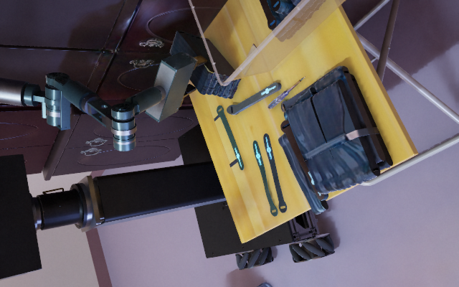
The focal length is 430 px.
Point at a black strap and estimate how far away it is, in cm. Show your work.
Position in the image: (279, 191)
Opposite edges: (264, 134), (284, 212)
Span in pixels = sqrt((284 - 264)^2 + (212 - 134)^2) = 81 px
Real span: about 20.1 cm
Depth = focal length * real span / span in pixels = 430 * 20.1 / 81 = 106.7 cm
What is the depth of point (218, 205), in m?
1.738
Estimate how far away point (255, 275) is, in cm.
200.0
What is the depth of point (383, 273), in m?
1.450
